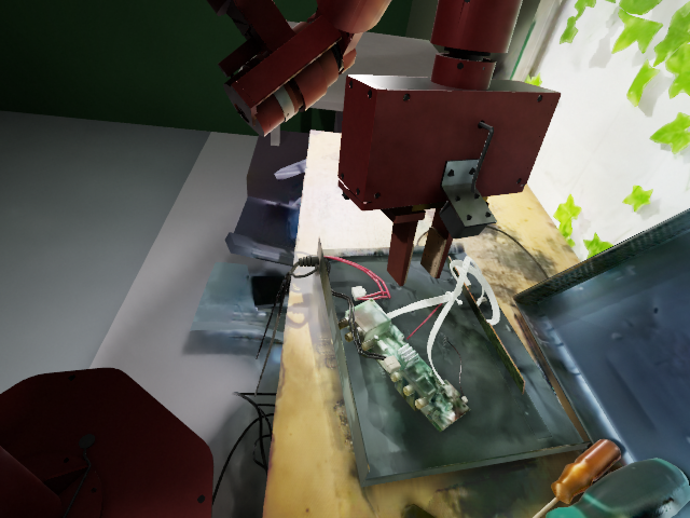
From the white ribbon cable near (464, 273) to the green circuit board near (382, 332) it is 4.2 inches.
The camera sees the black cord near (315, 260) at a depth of 17.5 inches.
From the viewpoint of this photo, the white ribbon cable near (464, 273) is 15.2 inches away.
